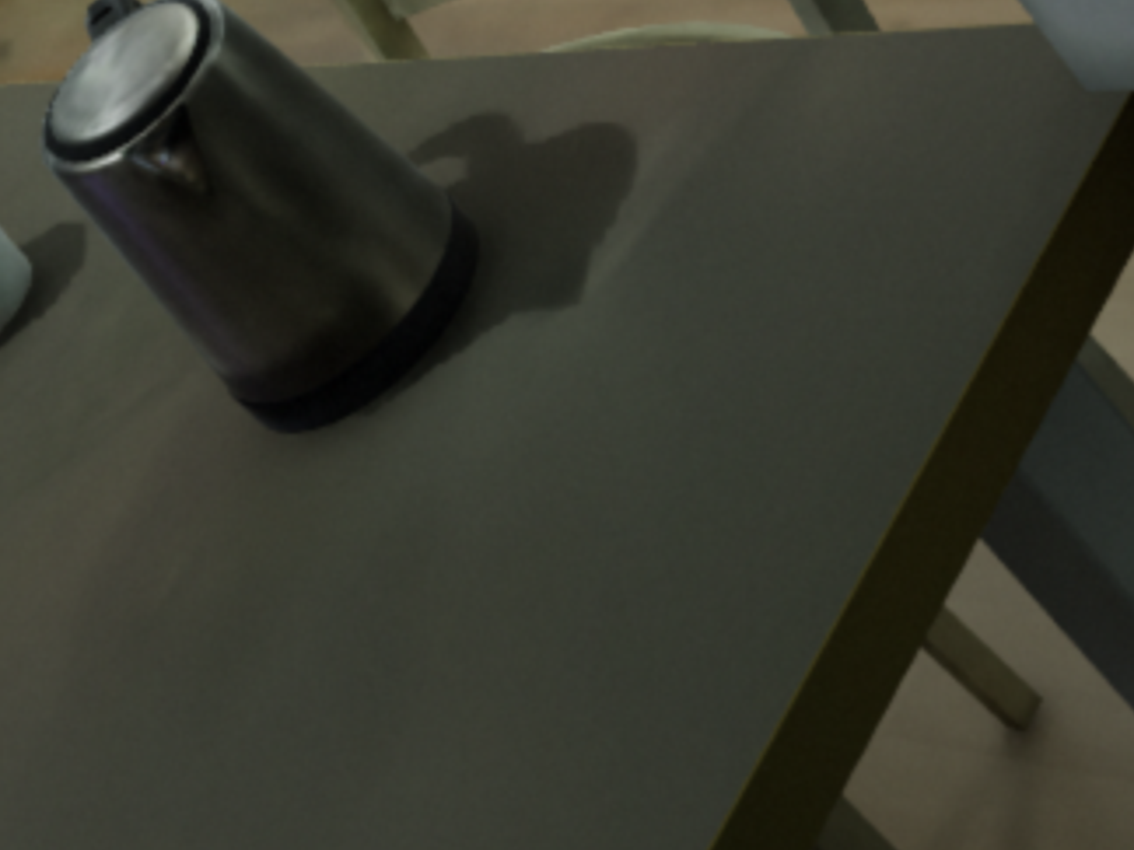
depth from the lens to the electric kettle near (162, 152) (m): 1.33
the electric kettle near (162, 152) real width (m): 0.12
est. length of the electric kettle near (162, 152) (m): 0.19
